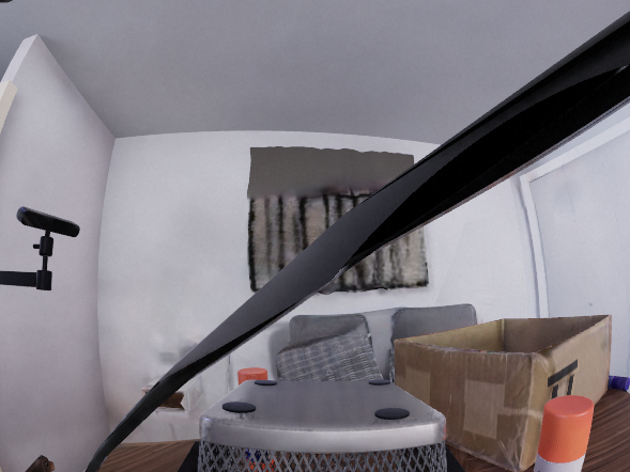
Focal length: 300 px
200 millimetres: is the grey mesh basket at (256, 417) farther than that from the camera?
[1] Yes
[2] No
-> [2]
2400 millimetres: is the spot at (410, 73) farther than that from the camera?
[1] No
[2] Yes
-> [1]
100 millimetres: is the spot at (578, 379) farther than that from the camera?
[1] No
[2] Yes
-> [2]
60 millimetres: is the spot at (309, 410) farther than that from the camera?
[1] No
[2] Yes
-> [2]
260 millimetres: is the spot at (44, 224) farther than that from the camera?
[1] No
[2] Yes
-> [2]
